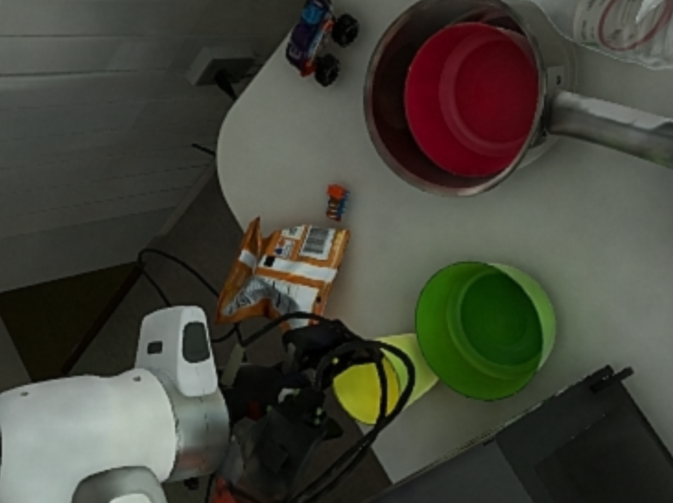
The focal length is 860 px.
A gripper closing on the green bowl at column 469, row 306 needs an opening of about 11.9 cm.
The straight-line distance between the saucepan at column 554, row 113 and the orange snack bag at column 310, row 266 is 30.3 cm.
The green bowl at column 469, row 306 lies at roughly 76.9 cm from the camera.
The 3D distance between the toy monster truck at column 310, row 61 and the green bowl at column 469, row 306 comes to 27.0 cm.
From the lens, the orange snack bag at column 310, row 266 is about 85.1 cm away.
